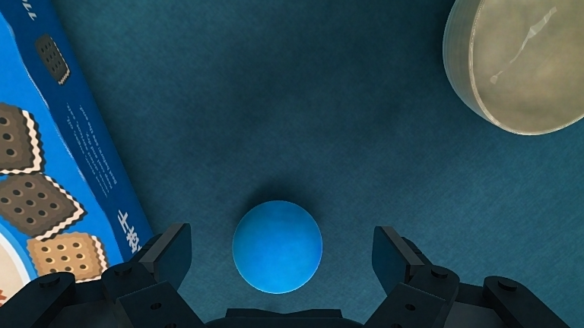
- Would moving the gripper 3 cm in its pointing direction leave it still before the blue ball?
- Yes
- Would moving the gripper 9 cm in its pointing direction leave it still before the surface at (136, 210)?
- No
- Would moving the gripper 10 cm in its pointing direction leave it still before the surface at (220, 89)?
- No
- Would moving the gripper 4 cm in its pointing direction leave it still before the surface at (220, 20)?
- Yes
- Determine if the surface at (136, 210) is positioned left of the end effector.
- Yes
